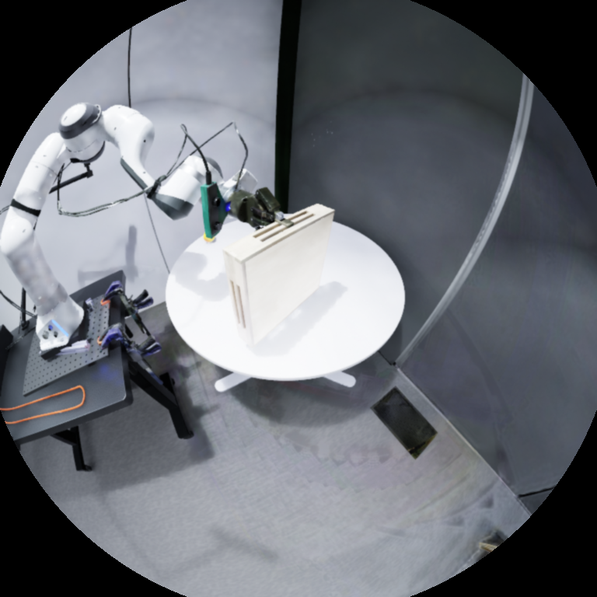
- How far back from the lens is pixel column 281, row 263?
- 17.7 inches.
- The wooden crate near column 265, row 303 closer than pixel column 277, row 438?
- Yes.
- Judge whether pixel column 196, row 391 lies more than 30 inches away from the camera.
- Yes.
- Between pixel column 136, row 257 and pixel column 188, row 249, which is nearer the lens?
- Pixel column 188, row 249.
- Quick one: depth of pixel column 71, row 233?
- 32.9 inches.
- Give me the range from the camera to pixel column 330, row 94.
- 35.1 inches.
